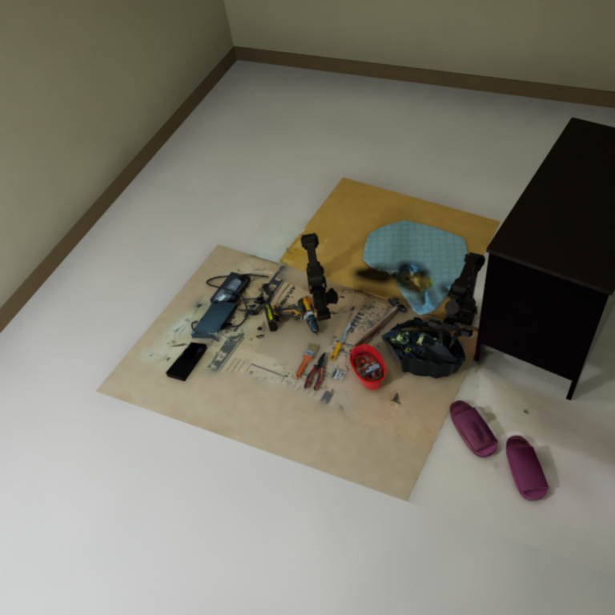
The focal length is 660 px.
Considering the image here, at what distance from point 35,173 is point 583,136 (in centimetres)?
271.7

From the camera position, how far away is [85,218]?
393.0 centimetres

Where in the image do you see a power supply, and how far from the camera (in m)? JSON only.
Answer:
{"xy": [236, 281], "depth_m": 3.515}

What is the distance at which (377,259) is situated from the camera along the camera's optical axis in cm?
352.7

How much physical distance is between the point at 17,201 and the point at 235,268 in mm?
1184

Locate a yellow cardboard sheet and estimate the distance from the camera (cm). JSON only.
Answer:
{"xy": [359, 202], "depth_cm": 384.2}

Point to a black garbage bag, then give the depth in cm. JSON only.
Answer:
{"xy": [394, 345], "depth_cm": 304.5}

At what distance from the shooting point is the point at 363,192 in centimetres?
389.6

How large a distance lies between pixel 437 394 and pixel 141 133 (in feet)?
8.420

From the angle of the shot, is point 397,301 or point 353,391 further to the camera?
point 397,301

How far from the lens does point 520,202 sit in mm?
2634

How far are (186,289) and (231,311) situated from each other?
0.338 meters

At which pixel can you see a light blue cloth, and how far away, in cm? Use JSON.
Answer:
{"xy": [440, 260], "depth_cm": 346.3}

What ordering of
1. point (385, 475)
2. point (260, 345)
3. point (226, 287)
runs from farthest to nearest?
point (226, 287), point (260, 345), point (385, 475)

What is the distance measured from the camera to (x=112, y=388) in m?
3.208

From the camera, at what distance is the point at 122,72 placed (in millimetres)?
3930

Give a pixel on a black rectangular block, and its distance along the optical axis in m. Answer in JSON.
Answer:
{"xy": [187, 355], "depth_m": 3.239}

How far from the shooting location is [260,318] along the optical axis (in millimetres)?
3377

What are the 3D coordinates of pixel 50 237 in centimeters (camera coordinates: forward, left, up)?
(372.4, 144.8, 39.5)

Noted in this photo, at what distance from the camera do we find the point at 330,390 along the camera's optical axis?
3050 millimetres

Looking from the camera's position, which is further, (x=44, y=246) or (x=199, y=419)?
(x=44, y=246)

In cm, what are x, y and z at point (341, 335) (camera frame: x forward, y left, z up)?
(324.6, -16.7, -13.6)
